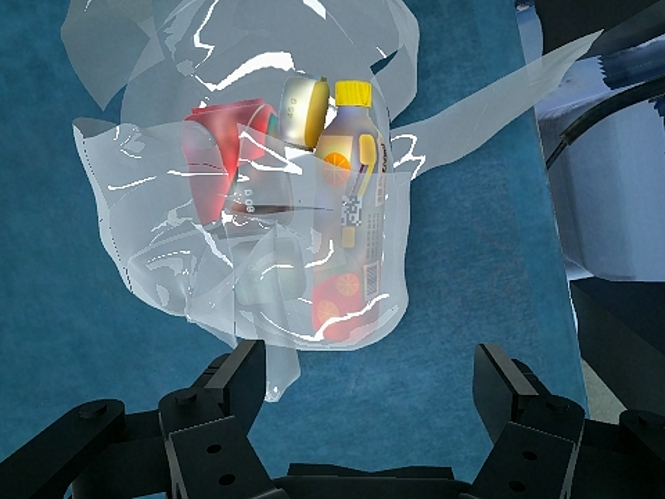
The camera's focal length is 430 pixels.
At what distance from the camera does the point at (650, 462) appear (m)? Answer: Around 0.081 m.
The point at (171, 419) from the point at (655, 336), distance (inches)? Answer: Around 23.3 in.
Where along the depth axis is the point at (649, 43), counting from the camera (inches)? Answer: Around 24.8 in.
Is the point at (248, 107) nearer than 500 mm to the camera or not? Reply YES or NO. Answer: YES.
